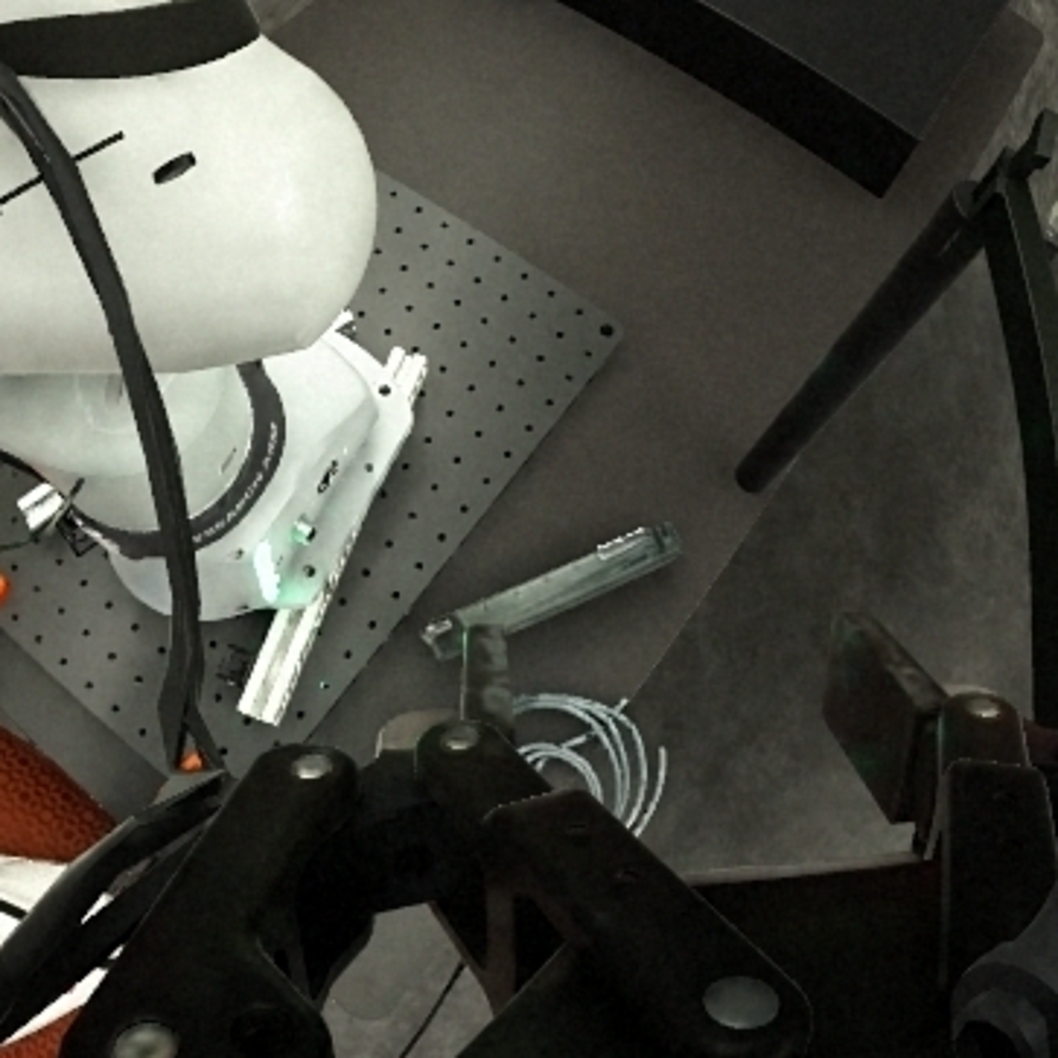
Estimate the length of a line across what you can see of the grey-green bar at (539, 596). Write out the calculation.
True size ≈ 17.8 cm
Edges: (431, 644), (677, 536)
Size in pixels = √((677 - 431)² + (644 - 536)²) = 269 px
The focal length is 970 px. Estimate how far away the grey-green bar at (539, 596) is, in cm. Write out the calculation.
Distance from the camera = focal length × true size / size in pixels = 970 × 17.8 / 269 = 64.2 cm
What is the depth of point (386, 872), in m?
0.116
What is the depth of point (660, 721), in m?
1.383
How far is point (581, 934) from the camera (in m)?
0.081
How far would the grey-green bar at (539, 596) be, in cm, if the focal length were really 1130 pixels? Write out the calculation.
Distance from the camera = focal length × true size / size in pixels = 1130 × 17.8 / 269 = 74.8 cm
